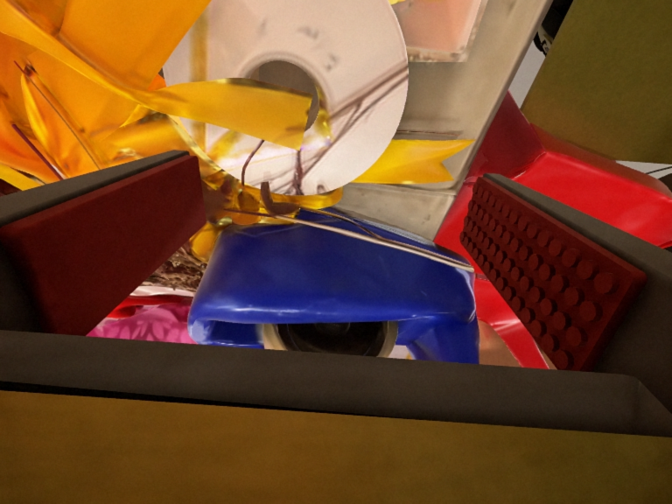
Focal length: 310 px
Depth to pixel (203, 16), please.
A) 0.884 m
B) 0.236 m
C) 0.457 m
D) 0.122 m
D
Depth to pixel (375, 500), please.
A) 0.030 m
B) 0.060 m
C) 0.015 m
C
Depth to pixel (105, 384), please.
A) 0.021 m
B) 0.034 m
A
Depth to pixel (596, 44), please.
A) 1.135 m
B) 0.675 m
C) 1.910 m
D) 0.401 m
D
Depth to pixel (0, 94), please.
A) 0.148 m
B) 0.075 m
A
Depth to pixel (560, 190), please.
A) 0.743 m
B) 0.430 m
B
